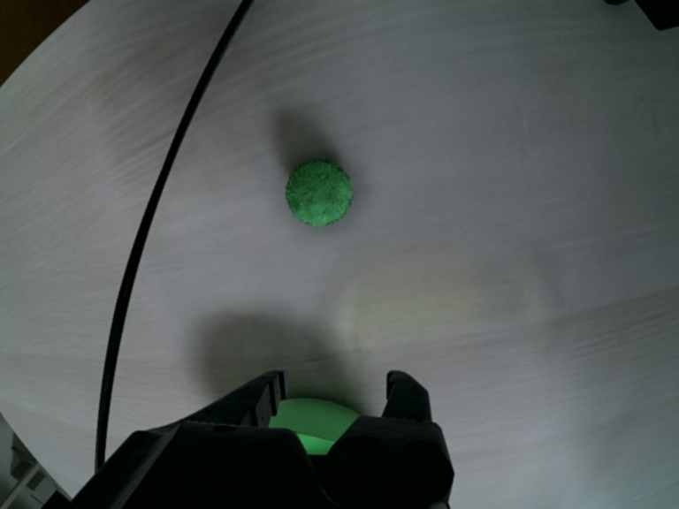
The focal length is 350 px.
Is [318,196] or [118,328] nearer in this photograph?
[118,328]

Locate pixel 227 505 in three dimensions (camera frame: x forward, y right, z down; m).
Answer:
(0.036, -0.015, 0.033)

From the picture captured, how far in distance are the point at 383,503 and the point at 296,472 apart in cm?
1.4

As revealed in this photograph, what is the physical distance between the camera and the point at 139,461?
51 millimetres

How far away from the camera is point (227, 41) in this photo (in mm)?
89

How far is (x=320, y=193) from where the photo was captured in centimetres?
12.9

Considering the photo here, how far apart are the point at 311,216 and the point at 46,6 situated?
1.630 metres

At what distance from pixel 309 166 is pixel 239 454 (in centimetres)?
10.8

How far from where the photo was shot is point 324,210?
0.437ft

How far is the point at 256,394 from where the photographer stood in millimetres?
98

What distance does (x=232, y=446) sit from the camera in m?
0.050

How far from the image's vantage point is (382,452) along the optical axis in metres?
0.049

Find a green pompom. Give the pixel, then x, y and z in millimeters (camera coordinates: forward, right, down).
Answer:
[310,203], at (131, -11, -19)

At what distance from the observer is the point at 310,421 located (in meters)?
0.173

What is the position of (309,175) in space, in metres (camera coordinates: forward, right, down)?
(0.130, -0.011, -0.030)

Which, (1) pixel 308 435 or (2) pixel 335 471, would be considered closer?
(2) pixel 335 471

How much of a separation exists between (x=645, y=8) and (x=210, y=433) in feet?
0.649
